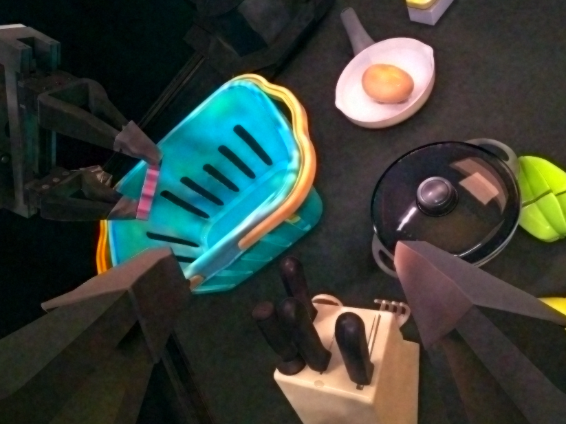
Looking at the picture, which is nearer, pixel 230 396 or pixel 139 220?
pixel 230 396

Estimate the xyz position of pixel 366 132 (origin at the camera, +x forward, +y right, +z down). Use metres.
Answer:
(0.404, 0.106, -0.098)

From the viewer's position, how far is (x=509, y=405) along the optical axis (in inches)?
2.55

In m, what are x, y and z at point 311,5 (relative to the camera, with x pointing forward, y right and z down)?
(0.487, 0.044, -0.305)

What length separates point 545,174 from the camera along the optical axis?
262 mm

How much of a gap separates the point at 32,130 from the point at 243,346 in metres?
0.301

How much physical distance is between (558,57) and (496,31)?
0.243ft

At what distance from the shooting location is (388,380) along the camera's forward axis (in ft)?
0.664

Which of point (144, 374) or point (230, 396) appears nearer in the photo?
point (144, 374)

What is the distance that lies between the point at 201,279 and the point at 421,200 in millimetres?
206

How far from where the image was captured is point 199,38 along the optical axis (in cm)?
63.1

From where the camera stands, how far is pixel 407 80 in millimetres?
359

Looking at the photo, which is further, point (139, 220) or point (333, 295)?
point (139, 220)

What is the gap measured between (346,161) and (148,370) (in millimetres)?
358

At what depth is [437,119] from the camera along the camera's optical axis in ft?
1.186

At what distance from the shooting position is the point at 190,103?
0.636 metres

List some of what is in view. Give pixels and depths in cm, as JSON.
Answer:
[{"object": "pink striped block", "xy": [144, 198], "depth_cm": 25.9}, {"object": "toy star fruit", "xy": [564, 209], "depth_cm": 24.6}, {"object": "toy kitchen knife", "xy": [313, 349], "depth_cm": 19.1}, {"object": "black round lid", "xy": [452, 205], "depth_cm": 25.3}, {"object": "turquoise basket", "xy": [244, 240], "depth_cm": 28.7}]

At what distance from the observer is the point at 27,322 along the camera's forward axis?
1.143 ft
